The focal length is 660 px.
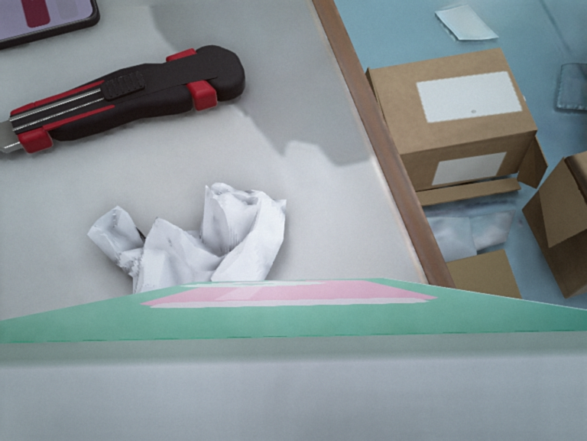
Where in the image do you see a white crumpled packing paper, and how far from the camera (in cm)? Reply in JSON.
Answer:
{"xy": [236, 254], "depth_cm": 37.1}

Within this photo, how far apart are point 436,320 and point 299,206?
356 mm

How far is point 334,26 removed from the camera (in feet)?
1.555

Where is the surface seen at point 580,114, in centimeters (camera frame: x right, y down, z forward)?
(57.1, -21.1, 132.1)

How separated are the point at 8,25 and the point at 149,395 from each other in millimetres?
465

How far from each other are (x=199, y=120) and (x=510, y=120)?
82.5cm

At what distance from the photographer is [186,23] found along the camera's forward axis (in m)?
0.470

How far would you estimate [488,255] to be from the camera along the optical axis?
3.509 ft

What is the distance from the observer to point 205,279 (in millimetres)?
381

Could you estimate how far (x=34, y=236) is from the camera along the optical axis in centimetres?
40.5

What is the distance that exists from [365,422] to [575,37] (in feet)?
4.982

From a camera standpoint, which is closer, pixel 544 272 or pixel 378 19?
pixel 544 272

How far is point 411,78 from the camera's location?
3.900 ft

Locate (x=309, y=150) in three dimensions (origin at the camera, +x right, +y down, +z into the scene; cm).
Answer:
(1.0, -4.6, 43.4)

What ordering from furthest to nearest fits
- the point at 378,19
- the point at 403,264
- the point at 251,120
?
the point at 378,19
the point at 251,120
the point at 403,264

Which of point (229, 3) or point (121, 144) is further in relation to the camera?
point (229, 3)

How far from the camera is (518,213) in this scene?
1233 mm

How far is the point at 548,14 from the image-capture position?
4.641 feet
